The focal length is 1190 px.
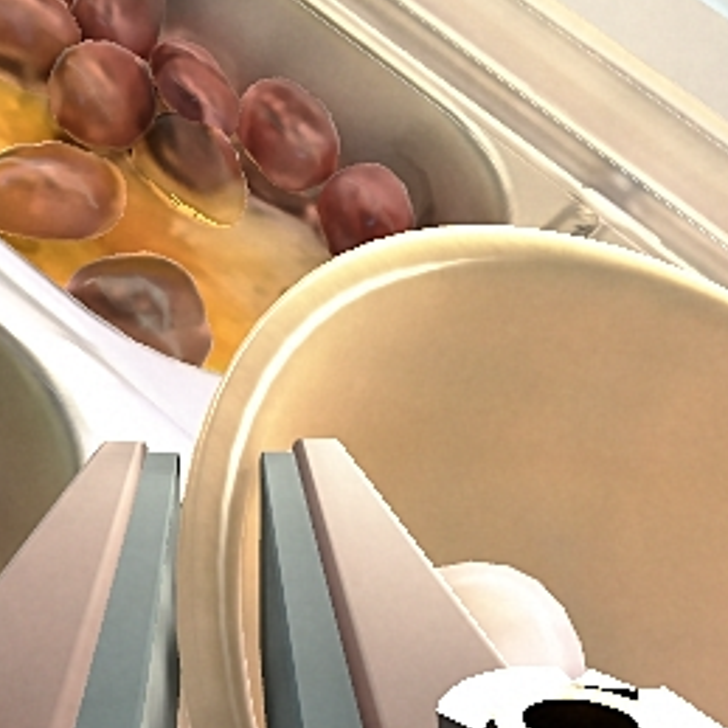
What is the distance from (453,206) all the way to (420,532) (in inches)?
14.50

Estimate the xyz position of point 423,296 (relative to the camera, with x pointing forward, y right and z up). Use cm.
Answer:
(14.2, 0.7, 0.8)

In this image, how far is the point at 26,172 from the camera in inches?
16.42

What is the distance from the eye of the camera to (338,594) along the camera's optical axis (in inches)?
2.69

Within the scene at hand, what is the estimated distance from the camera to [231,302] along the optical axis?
467mm

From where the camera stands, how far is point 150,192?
1.633 ft

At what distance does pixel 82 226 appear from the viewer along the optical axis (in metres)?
0.430

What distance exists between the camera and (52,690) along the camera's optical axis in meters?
0.053

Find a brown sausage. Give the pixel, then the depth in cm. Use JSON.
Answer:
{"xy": [96, 96], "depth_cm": 48.4}

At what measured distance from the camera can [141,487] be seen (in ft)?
0.304

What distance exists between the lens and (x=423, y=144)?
531mm

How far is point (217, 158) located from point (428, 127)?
0.299 ft

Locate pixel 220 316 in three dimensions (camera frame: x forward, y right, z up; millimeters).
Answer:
(458, -56, 18)

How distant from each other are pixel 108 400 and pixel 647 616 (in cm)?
17.1
